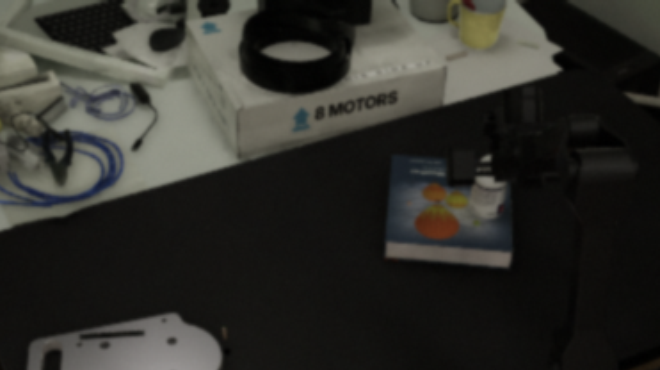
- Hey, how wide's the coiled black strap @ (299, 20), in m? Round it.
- approximately 0.2 m
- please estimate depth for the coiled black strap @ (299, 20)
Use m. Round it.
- approximately 2.1 m
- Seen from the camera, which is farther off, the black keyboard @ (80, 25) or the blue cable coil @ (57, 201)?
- the black keyboard
